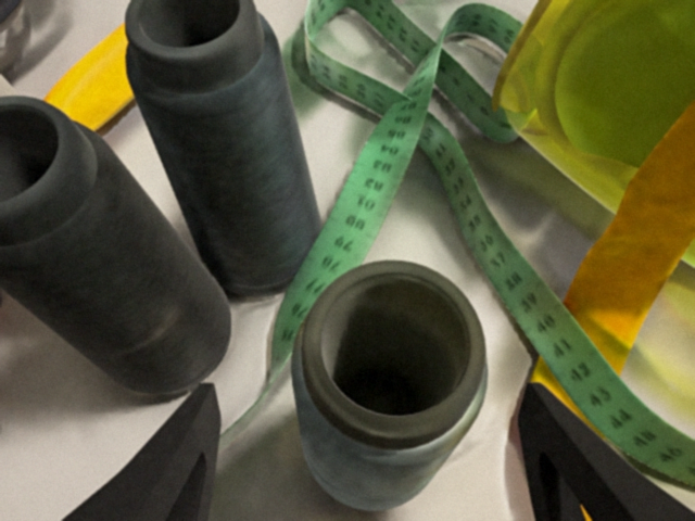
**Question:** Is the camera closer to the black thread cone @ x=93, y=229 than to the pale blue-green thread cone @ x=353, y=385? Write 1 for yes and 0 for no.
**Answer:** 1

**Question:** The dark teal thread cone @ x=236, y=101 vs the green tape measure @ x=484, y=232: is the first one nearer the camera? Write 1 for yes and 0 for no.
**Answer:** 1

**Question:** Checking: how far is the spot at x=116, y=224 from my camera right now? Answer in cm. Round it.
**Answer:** approximately 12 centimetres

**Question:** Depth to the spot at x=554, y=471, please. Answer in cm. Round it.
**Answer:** approximately 12 centimetres

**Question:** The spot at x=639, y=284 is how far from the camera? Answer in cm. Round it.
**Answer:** approximately 20 centimetres

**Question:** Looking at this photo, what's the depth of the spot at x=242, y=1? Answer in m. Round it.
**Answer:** approximately 0.13 metres

